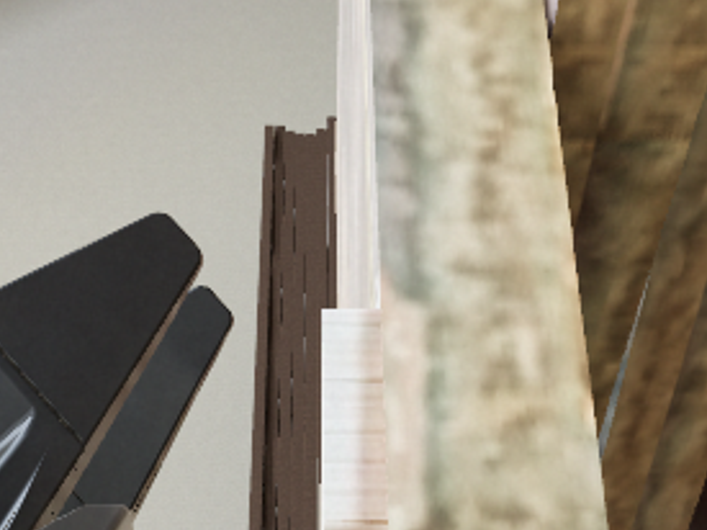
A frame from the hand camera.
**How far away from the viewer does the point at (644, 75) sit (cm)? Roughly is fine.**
About 15 cm.

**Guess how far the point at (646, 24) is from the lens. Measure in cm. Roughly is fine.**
Maybe 15 cm.

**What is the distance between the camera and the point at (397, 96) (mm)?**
I'd say 143 mm.

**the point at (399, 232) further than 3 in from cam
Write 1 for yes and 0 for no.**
1

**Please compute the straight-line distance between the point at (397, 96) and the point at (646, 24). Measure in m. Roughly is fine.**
About 0.03 m, straight-line.

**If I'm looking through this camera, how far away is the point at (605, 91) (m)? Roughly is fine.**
I'd say 0.16 m.

